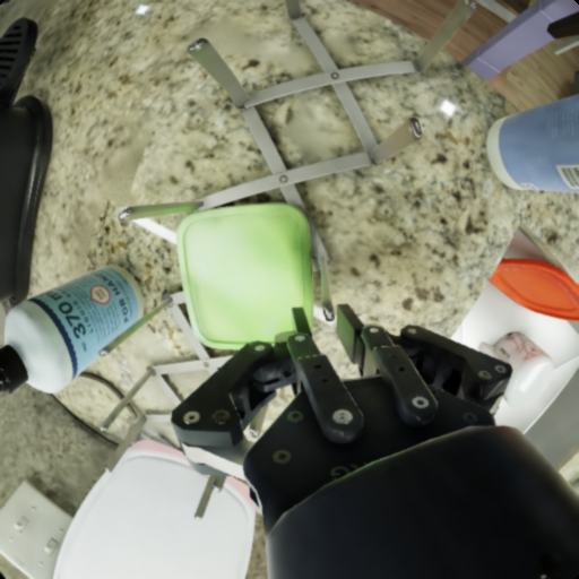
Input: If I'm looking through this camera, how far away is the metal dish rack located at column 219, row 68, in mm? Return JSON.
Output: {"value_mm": 108}
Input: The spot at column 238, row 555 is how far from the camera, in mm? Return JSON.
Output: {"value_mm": 219}
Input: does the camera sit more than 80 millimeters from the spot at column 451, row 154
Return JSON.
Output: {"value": true}
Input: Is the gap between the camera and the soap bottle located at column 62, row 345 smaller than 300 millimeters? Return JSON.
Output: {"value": true}
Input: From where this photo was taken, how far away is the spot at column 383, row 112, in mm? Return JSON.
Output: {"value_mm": 167}
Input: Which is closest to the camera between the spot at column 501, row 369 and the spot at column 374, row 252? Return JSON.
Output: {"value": "spot at column 501, row 369"}
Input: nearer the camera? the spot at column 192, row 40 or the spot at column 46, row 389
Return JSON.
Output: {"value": "spot at column 46, row 389"}
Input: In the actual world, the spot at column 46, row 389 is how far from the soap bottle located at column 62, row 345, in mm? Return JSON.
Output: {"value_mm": 38}
